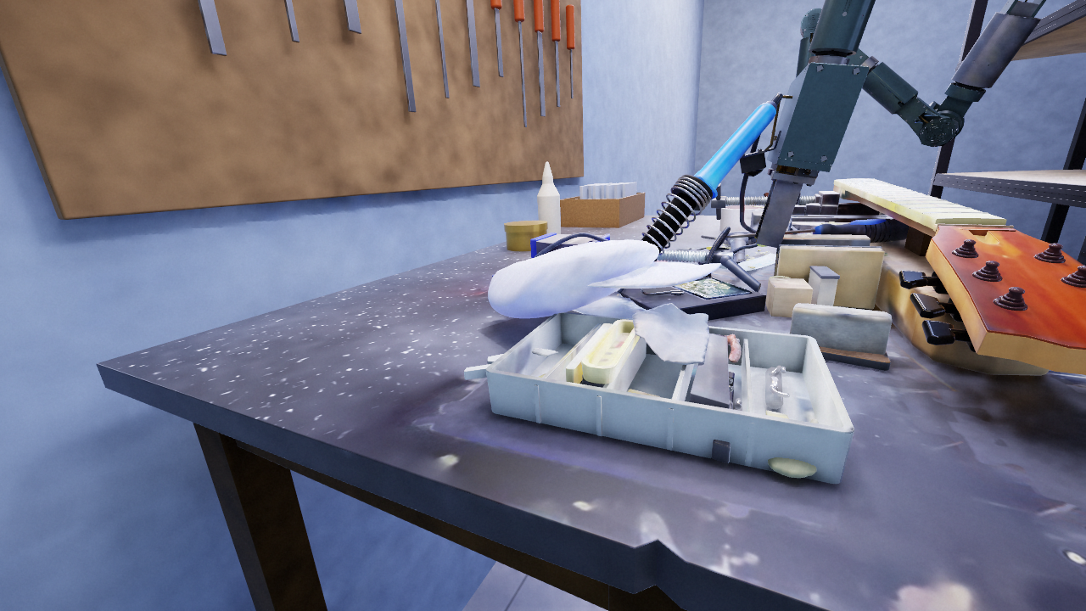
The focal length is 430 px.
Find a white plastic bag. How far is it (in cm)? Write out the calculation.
Position in the image: (569, 288)
Endpoints: (595, 242), (607, 295)
Span in the image = sqrt((607 - 595)^2 + (295 - 242)^2) = 54 px
Real span: about 4.3 cm
Depth = focal length * real span / span in the image = 430 * 4.3 / 54 = 34.2 cm
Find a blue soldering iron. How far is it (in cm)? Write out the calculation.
Position in the image: (752, 123)
Endpoints: (706, 184), (777, 108)
Span in the image = sqrt((777 - 706)^2 + (184 - 108)^2) = 104 px
Real span: about 10.1 cm
Depth = focal length * real span / span in the image = 430 * 10.1 / 104 = 41.8 cm
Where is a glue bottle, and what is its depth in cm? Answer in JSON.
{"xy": [551, 203], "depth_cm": 91.3}
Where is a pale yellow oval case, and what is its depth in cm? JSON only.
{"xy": [607, 358], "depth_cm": 26.4}
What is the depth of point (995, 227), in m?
0.313
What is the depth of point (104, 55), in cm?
37.3
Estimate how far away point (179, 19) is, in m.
0.415
